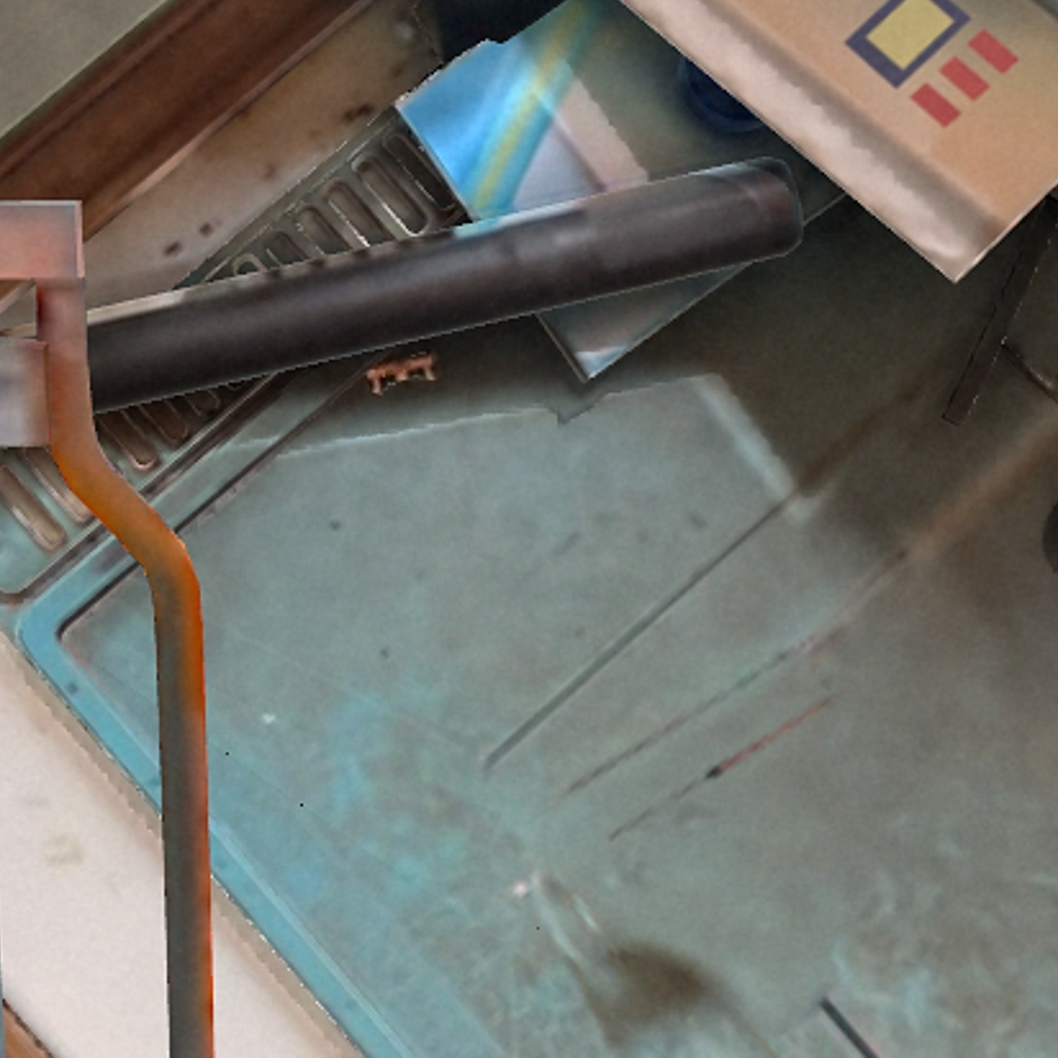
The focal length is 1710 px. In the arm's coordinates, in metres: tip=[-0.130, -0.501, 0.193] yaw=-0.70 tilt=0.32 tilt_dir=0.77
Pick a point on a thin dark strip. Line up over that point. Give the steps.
Thin dark strip: at (964, 391)
Going straight down, the gripper lands at: (389, 698)
Offset right in the image ≈ 0.094 m
Offset up in the image ≈ 0.048 m
Image right, in the arm's axes = (cos(yaw), sin(yaw)) = (cos(-0.70), sin(-0.70)) = (0.765, -0.644)
Image up, in the arm's axes = (-sin(yaw), cos(yaw)) = (0.644, 0.765)
Move = offset right × image right + offset up × image up = 0.094 × (0.765, -0.644) + 0.048 × (0.644, 0.765) = (0.103, -0.024) m
Goal = tip + move = (-0.130, -0.501) + (0.103, -0.024) = (-0.027, -0.525) m
Length of the move = √(0.103² + (-0.024)²) = 0.106 m
Lined up before moving (within 0.02 m)? 0.106 ≥ 0.02, so no
